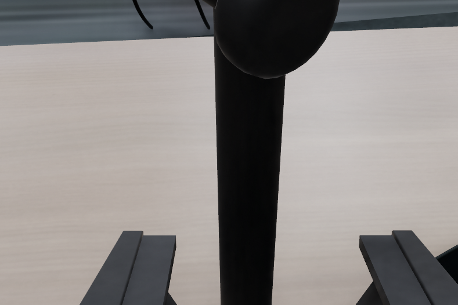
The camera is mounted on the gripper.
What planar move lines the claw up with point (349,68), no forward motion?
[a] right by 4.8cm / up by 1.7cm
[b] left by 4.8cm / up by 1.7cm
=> [a] right by 4.8cm / up by 1.7cm
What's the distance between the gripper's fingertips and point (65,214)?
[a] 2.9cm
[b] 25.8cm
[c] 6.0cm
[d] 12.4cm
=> [d] 12.4cm
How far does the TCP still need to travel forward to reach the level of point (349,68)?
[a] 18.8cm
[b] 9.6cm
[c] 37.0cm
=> [a] 18.8cm
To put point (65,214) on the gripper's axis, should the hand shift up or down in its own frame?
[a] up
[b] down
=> [b] down
